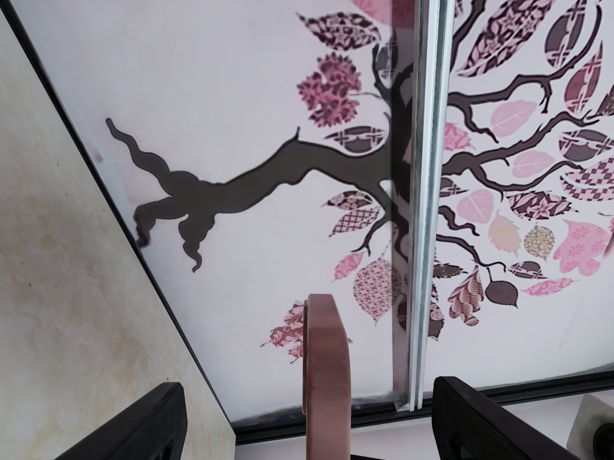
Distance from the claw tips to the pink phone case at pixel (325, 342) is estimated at 1.6 cm.
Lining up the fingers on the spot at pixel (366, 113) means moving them 8.9 cm to the right and 6.6 cm up.
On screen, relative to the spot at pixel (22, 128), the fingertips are lower.
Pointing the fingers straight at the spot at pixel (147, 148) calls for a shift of 19.9 cm to the left and 2.4 cm up.
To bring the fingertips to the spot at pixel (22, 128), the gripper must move 25.3 cm to the left, 5.4 cm up and 26.1 cm forward.
